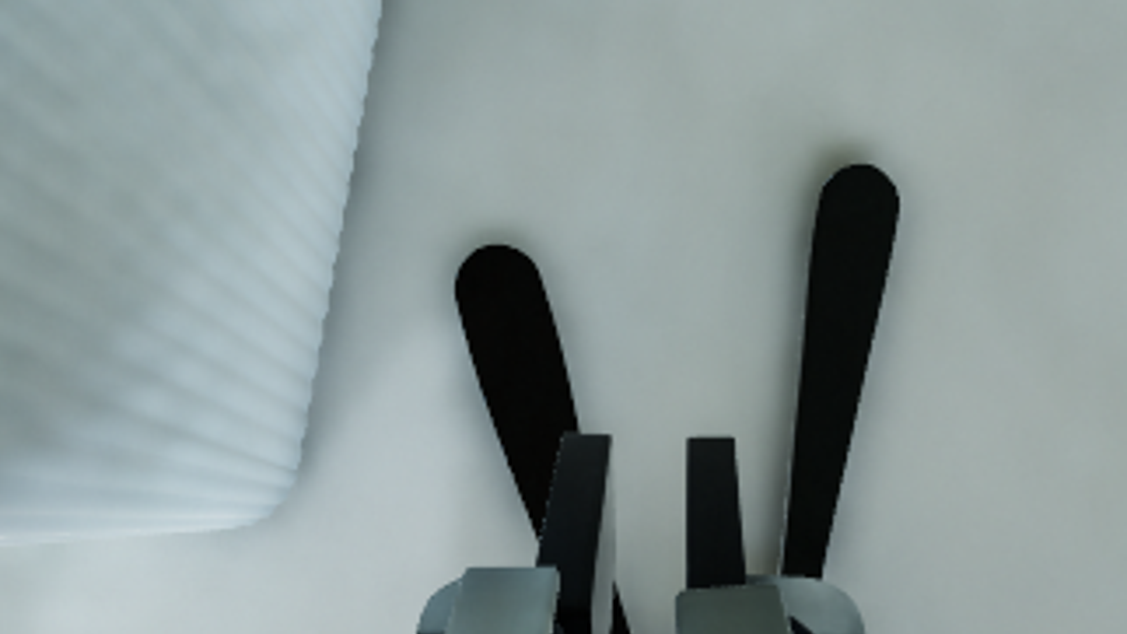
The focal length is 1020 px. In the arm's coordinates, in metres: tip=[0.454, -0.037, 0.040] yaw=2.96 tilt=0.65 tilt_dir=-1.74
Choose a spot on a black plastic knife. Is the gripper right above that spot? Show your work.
Black plastic knife: pixel (533, 436)
Spot straight below the gripper: (665, 508)
Offset right in the picture: about -0.028 m
Offset up in the picture: about 0.015 m
Picture right, in the arm's axes = (cos(yaw), sin(yaw)) = (cos(2.96), sin(2.96)) = (-0.984, 0.181)
Picture up, in the arm's axes = (-sin(yaw), cos(yaw)) = (-0.181, -0.984)
Move = offset right * picture right + offset up * picture up = -0.028 * (-0.984, 0.181) + 0.015 * (-0.181, -0.984) = (0.025, -0.020) m
New position = tip + move = (0.454, -0.037) + (0.025, -0.020) = (0.479, -0.057) m
Distance to move = sqrt(0.025^2 + (-0.020)^2) = 0.032 m
Lined up (within 0.02 m)? 0.032 >= 0.02, so no
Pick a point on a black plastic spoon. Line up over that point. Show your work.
Black plastic spoon: pixel (848, 236)
Spot straight below the gripper: (665, 508)
Offset right in the picture: about 0.040 m
Offset up in the picture: about 0.058 m
Picture right, in the arm's axes = (cos(yaw), sin(yaw)) = (cos(2.96), sin(2.96)) = (-0.984, 0.181)
Picture up, in the arm's axes = (-sin(yaw), cos(yaw)) = (-0.181, -0.984)
Move = offset right * picture right + offset up * picture up = 0.040 * (-0.984, 0.181) + 0.058 * (-0.181, -0.984) = (-0.050, -0.050) m
New position = tip + move = (0.454, -0.037) + (-0.050, -0.050) = (0.404, -0.087) m
Distance to move = sqrt((-0.050)^2 + (-0.050)^2) = 0.071 m
Already lined up (within 0.02 m)? 0.071 >= 0.02, so no
